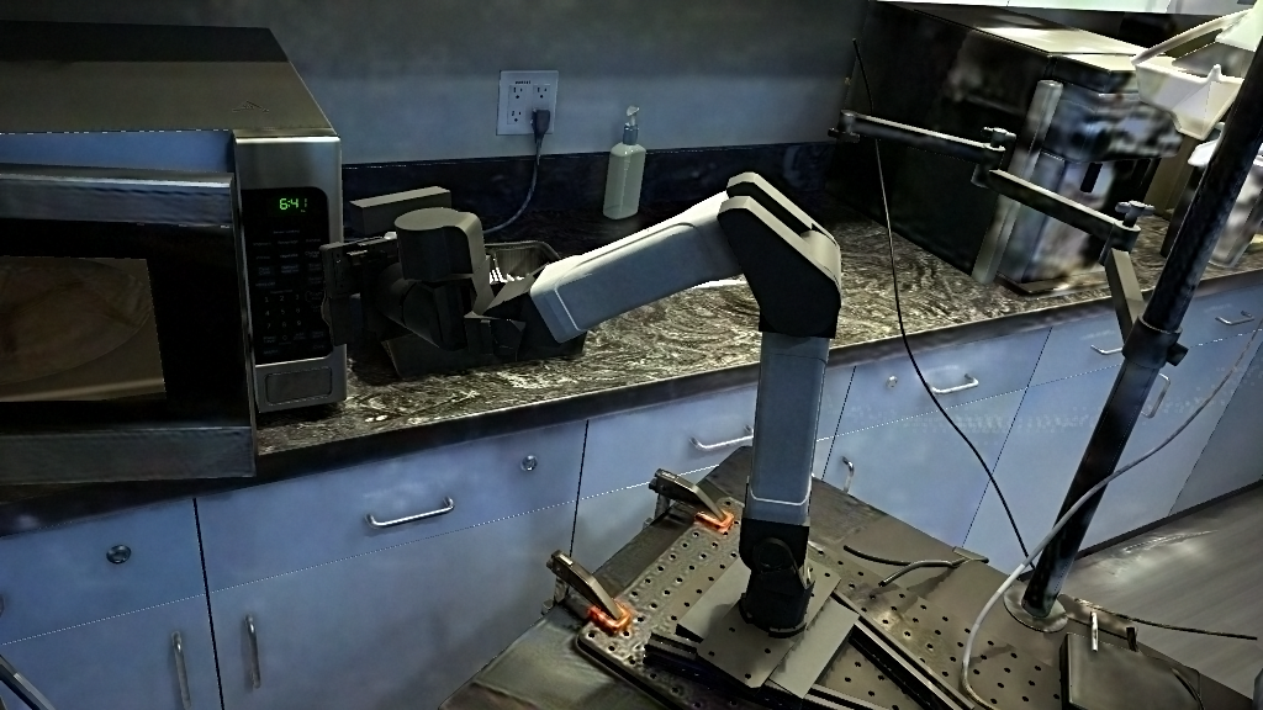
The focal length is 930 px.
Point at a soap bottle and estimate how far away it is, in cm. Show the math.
Pixel: (627, 165)
Opposite edges: (618, 219), (629, 145)
Span in pixels = √((629 − 618)² + (219 − 145)²) = 75 px
True span ≈ 14.0 cm
Depth = focal length × true span / span in pixels = 930 × 14.0 / 75 = 173.6 cm
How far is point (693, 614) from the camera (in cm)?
94.1
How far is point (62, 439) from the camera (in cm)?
89.7
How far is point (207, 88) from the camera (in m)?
1.02
